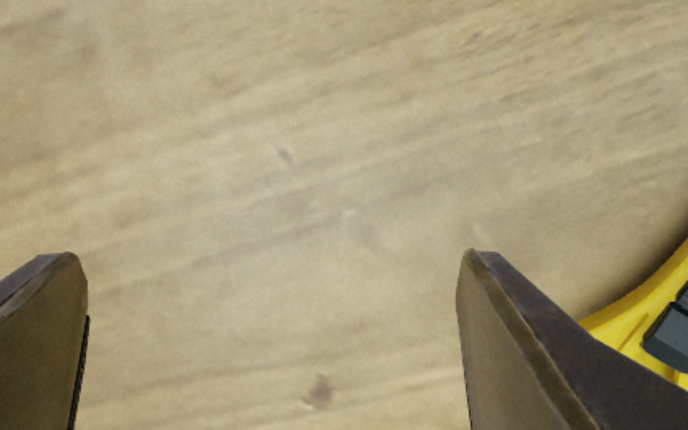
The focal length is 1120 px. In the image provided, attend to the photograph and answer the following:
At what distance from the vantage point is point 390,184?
0.251 meters

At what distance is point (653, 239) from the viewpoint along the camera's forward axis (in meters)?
0.246

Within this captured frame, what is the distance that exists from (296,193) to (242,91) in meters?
0.027

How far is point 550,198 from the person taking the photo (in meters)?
0.246

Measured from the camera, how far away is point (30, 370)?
12.3 centimetres

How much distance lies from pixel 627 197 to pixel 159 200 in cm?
10.6

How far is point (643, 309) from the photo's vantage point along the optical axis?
242 millimetres

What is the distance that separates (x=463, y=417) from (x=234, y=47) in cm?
10.5

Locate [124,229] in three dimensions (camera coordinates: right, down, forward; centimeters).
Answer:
(-5.2, 0.3, 26.8)

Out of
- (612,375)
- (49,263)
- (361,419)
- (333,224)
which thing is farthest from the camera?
(361,419)

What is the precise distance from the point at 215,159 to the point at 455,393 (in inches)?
3.18

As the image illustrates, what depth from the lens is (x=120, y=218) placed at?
26.6 cm

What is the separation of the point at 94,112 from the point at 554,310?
0.534 feet

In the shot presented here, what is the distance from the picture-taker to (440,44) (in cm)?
23.5

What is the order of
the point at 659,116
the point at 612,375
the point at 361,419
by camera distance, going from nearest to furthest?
the point at 612,375 < the point at 659,116 < the point at 361,419

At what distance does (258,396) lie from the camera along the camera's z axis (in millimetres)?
282

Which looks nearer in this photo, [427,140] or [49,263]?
[49,263]

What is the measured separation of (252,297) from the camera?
27.0 centimetres

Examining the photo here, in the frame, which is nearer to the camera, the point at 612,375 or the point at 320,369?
the point at 612,375

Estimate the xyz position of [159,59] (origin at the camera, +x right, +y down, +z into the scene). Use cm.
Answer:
(-4.1, -3.4, 24.7)

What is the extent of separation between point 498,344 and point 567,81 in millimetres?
128

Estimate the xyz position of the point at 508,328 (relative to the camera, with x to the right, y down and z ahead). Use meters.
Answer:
(0.016, 0.011, 0.111)

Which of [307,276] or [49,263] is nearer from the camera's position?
[49,263]
